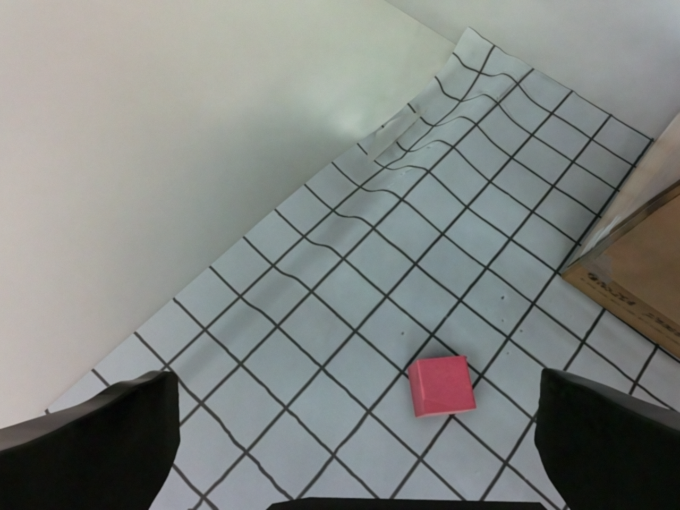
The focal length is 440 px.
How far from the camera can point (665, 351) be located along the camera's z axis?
36.1cm

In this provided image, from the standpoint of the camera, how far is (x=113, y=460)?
0.085 meters

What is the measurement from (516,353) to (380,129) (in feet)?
0.853

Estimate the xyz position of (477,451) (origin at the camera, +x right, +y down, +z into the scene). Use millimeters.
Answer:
(99, 142, 321)

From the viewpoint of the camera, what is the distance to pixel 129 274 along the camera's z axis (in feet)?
1.268

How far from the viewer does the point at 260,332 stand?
1.141ft

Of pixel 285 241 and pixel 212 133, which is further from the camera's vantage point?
pixel 212 133

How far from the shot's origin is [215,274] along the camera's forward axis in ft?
1.252

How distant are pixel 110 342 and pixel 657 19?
53.9 cm

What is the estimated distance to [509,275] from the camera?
380 millimetres

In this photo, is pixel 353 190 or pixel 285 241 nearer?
pixel 285 241

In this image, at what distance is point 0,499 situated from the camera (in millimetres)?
57

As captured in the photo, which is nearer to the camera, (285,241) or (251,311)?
(251,311)

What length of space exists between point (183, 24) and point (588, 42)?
440 mm

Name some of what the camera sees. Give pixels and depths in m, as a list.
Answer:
- red cube block (441, 392): 0.302 m

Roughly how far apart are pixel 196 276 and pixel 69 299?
105mm

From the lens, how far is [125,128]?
1.481 feet

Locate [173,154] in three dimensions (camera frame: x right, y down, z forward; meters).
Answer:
(-0.166, -0.100, 0.442)
